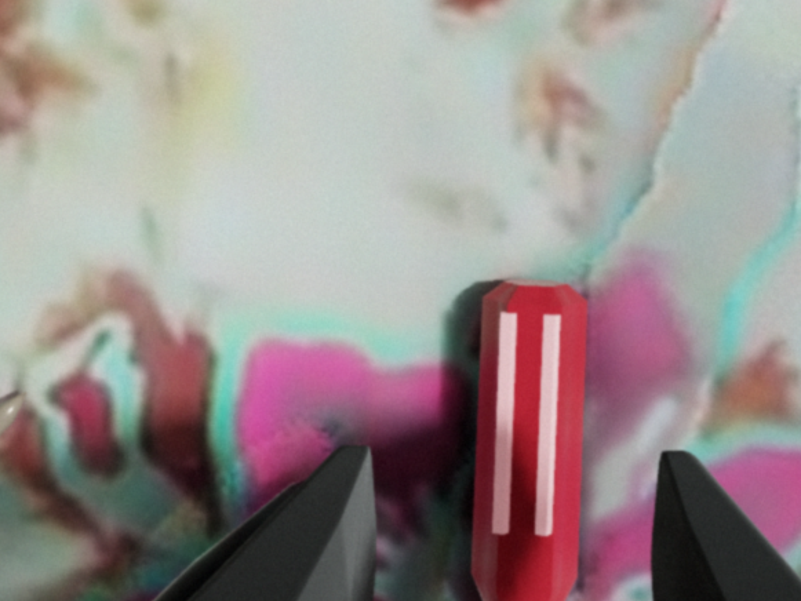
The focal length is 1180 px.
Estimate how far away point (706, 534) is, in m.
0.091
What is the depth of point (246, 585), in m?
0.081
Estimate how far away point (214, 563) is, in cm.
14.1
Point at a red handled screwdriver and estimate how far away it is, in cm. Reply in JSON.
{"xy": [520, 452], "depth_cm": 13.8}
